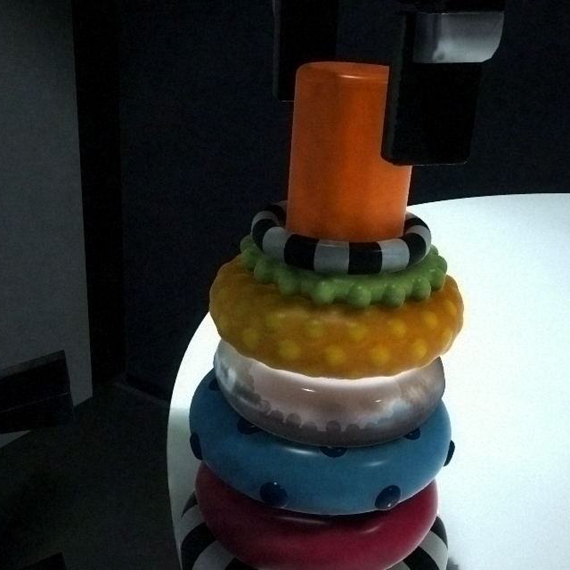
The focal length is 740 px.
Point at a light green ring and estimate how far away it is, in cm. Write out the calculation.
Position in the image: (316, 285)
Opposite edges: (244, 267), (445, 280)
Apparent size = sqrt((445 - 244)^2 + (280 - 267)^2) = 201 px
Physical size: about 6.4 cm
Distance = focal length * physical size / apparent size = 740 * 6.4 / 201 = 23.6 cm
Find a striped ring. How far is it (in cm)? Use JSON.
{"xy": [396, 258], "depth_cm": 22.4}
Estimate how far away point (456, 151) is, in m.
0.19
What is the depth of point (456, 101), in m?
0.19
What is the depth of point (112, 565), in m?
1.64
